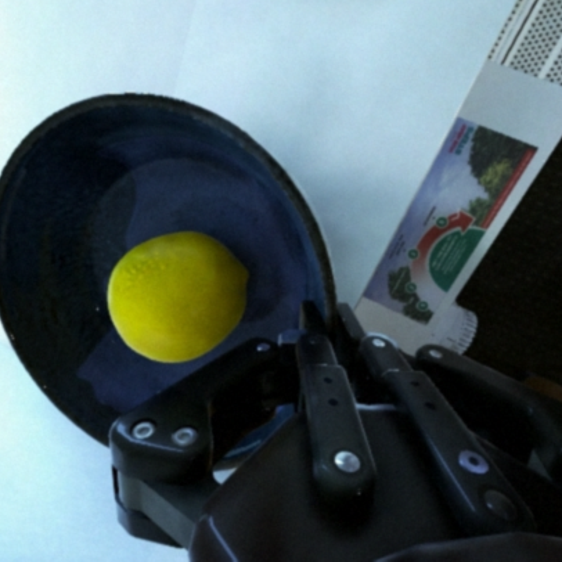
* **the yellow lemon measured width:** 0.067 m
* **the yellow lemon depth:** 0.155 m
